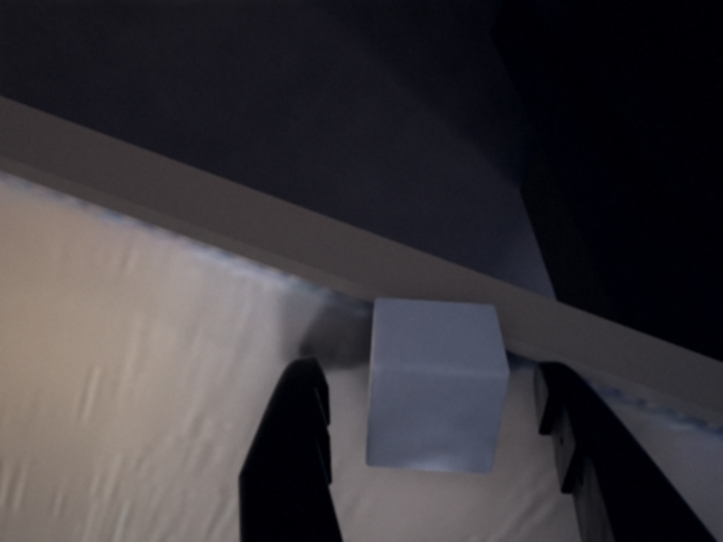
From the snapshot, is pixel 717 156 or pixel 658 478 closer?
pixel 658 478

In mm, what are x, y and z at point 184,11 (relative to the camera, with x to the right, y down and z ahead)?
(-191, -279, 838)

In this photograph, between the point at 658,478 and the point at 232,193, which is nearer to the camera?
the point at 658,478

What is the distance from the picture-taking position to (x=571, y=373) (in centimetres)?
12.4

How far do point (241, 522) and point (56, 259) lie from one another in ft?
0.174

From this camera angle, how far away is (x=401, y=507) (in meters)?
0.150

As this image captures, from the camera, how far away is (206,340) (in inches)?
5.21

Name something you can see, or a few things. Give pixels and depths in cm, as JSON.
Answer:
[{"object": "white block", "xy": [435, 390], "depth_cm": 11.2}]

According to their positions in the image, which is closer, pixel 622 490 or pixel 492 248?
pixel 622 490

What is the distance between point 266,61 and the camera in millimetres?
861

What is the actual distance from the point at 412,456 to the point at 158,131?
0.846 meters

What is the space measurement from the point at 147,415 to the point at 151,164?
0.045 metres

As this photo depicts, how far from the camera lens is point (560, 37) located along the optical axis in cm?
83.7

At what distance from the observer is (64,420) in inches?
5.61

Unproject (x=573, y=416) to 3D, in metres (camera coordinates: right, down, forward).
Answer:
(0.031, 0.022, 0.116)

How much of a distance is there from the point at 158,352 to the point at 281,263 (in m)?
0.028

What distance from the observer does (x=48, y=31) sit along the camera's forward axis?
85.4 centimetres

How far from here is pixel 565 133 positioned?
504 mm
